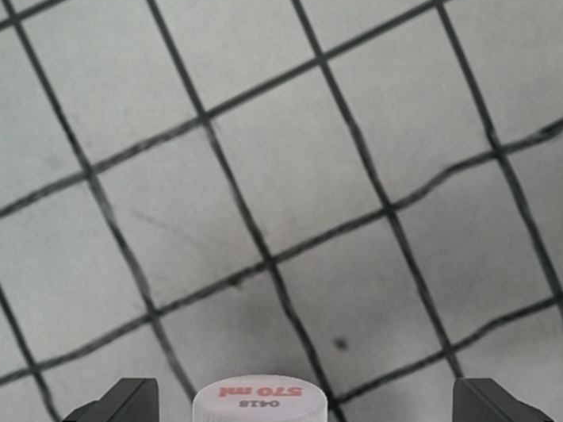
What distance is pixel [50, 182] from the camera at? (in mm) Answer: Maybe 156 mm.
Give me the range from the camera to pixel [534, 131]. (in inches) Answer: It's roughly 6.0 in from the lens.
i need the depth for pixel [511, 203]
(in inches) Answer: It's roughly 6.1 in from the lens.
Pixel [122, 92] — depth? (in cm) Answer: Its depth is about 15.6 cm.
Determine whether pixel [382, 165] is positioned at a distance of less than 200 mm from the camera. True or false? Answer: True
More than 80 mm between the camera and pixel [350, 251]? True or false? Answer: True
